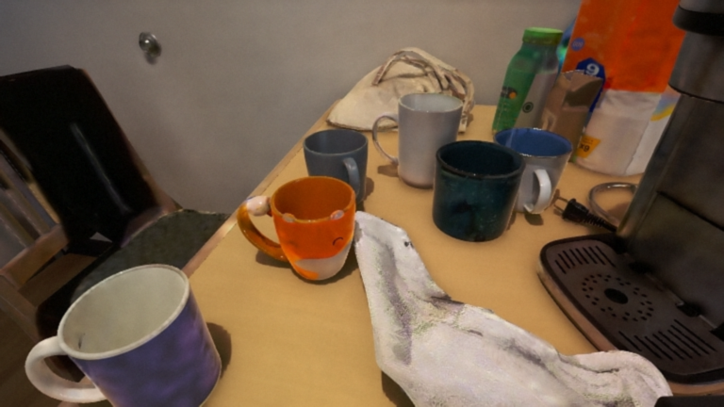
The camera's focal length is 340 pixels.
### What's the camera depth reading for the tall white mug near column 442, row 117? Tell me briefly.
Roughly 45.6 centimetres from the viewpoint.

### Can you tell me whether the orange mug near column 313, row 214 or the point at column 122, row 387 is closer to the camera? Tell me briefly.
That's the point at column 122, row 387.

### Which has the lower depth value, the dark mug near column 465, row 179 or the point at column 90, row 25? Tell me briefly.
The dark mug near column 465, row 179 sits closer.

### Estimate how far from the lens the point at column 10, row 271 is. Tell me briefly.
Estimated at 70.8 centimetres.

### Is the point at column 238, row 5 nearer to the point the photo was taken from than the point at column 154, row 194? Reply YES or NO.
YES.

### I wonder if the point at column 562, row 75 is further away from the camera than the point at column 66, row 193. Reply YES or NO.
NO.

